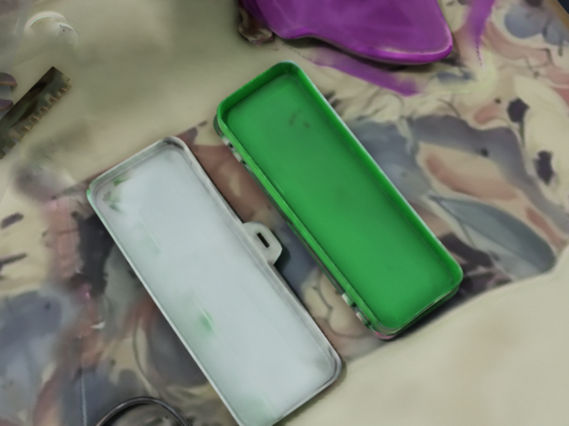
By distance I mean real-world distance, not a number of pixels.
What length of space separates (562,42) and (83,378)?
0.437m

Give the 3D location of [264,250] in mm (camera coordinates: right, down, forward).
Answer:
(-13, 25, 650)

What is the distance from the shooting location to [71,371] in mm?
629

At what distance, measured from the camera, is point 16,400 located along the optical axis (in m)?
0.620

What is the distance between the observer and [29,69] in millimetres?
707

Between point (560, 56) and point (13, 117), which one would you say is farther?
point (560, 56)

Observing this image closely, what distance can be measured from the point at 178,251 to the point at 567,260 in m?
0.273

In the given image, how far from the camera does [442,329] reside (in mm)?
656

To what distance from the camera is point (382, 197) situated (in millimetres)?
673

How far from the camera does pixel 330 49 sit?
73.0cm

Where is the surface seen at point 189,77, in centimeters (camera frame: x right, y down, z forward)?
(-7.0, -10.0, 71.3)

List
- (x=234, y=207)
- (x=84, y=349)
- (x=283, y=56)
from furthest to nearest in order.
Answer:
(x=283, y=56) > (x=234, y=207) > (x=84, y=349)

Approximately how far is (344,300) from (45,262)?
0.204 m

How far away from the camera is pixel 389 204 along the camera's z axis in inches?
26.44

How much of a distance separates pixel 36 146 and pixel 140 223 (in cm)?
9.6

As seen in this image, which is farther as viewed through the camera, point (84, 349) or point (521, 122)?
point (521, 122)

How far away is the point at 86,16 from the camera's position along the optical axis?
2.382 ft

